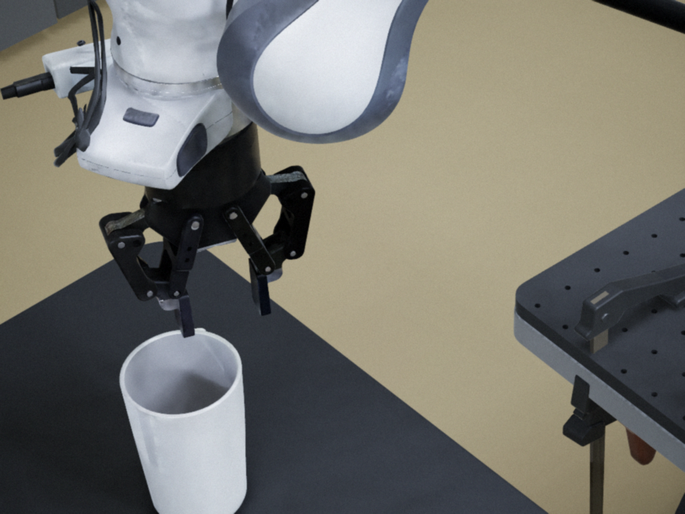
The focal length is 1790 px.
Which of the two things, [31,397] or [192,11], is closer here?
[192,11]

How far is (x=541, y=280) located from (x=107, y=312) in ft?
1.167

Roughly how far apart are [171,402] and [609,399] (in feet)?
1.044

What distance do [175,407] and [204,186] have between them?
260mm

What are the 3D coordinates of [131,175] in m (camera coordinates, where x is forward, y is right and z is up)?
(1.025, -0.121, 0.047)

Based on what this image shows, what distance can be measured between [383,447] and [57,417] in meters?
0.253

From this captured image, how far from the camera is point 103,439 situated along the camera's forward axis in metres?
1.353

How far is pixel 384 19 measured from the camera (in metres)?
0.910

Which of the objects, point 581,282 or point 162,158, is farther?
point 581,282

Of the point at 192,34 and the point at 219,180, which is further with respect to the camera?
the point at 219,180

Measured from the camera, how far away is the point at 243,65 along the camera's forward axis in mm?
928

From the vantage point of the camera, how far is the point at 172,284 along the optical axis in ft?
3.808

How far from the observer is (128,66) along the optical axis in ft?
3.405

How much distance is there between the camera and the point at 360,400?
136.9 cm

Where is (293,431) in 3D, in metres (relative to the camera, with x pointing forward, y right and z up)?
(1.349, -0.037, -0.131)

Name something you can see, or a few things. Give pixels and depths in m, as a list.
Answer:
- white mug (197, 375): 1.280 m

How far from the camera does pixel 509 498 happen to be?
50.68 inches

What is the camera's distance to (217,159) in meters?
1.080
